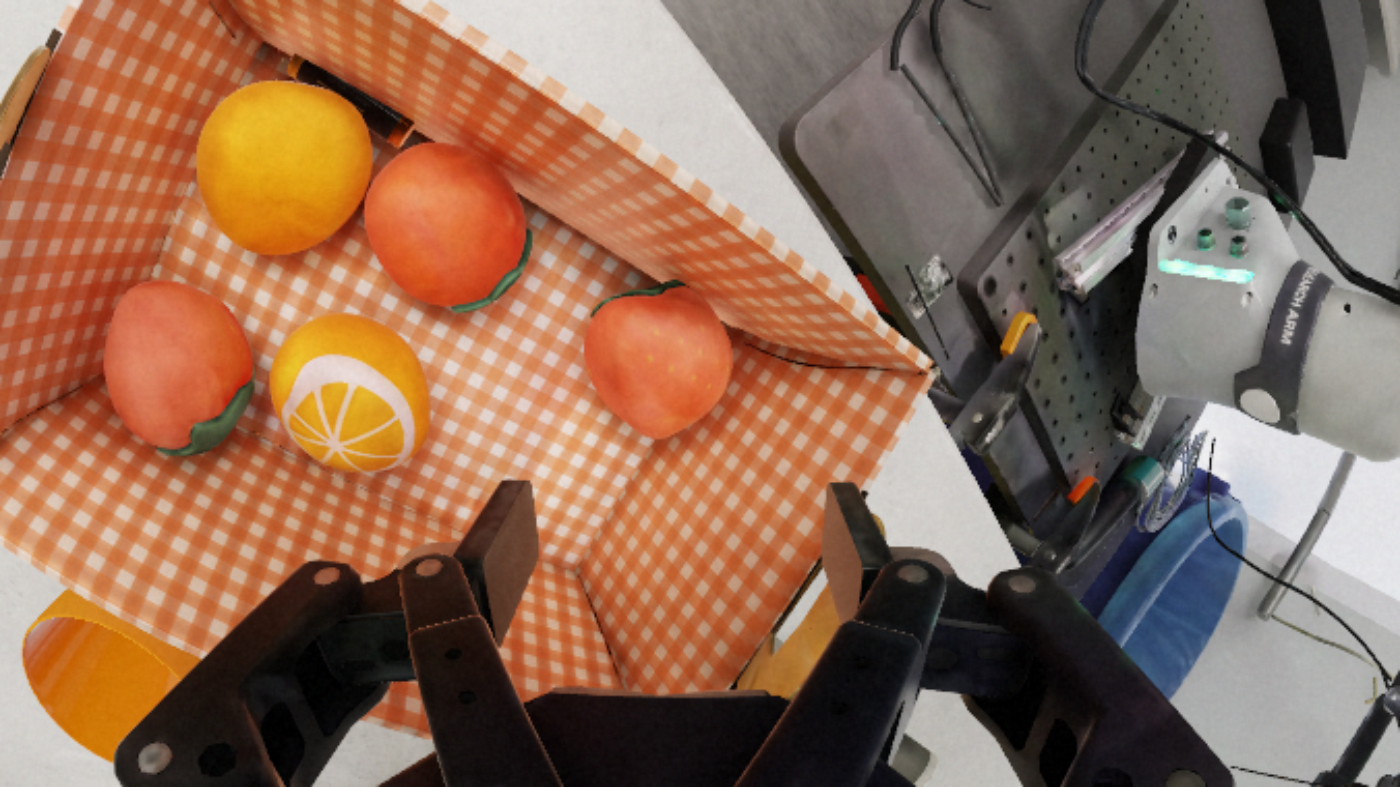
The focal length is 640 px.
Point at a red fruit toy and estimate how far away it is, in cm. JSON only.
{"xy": [645, 348], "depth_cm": 19.7}
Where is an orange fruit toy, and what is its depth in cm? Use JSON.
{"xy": [322, 392], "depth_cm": 16.8}
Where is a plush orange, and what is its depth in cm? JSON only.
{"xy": [309, 187], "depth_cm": 15.0}
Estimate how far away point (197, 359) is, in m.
0.15
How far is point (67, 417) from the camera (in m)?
0.13
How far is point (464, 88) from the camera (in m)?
0.14
